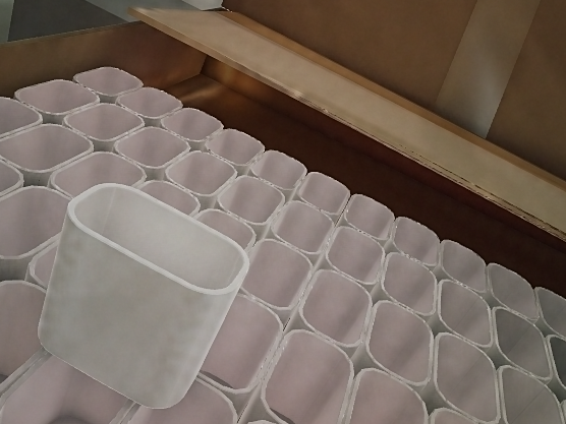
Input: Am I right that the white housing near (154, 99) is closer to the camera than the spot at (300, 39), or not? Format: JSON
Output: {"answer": true}
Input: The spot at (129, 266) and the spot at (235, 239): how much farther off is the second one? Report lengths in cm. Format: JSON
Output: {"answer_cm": 12.3}
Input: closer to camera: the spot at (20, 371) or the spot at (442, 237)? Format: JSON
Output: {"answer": "spot at (20, 371)"}
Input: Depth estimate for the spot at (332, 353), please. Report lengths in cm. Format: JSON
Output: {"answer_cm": 20.4}
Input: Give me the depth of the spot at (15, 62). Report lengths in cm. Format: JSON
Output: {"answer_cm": 26.4}
